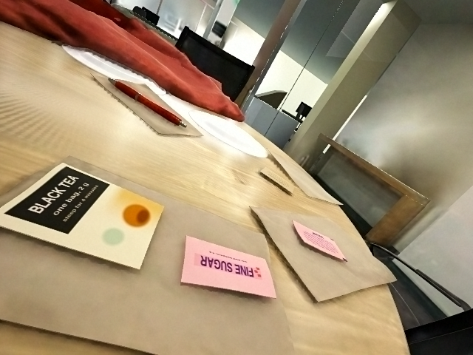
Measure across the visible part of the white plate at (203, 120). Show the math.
Physical span ≈ 18.7 cm
Edge pixels: (189, 111), (267, 154)
Span in pixels = √((267 - 189)² + (154 - 111)²) = 89 px
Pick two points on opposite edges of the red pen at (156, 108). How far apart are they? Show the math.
Physical span ≈ 13.8 cm
Edge pixels: (108, 78), (186, 126)
Span in pixels = √((186 - 108)² + (126 - 78)²) = 92 px
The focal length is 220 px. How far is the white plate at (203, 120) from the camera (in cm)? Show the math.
Distance from the camera = focal length · physical span / span in pixels = 220 · 18.7 / 89 = 46.2 cm
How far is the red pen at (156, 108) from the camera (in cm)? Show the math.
Distance from the camera = focal length · physical span / span in pixels = 220 · 13.8 / 92 = 33.0 cm
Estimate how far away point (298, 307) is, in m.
0.151
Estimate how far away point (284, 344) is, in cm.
12.0
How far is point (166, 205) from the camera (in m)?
0.164
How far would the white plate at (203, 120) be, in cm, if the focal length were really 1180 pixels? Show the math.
Distance from the camera = focal length · physical span / span in pixels = 1180 · 18.7 / 89 = 247.9 cm
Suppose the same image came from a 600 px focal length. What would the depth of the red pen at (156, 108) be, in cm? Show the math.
Distance from the camera = focal length · physical span / span in pixels = 600 · 13.8 / 92 = 90.0 cm
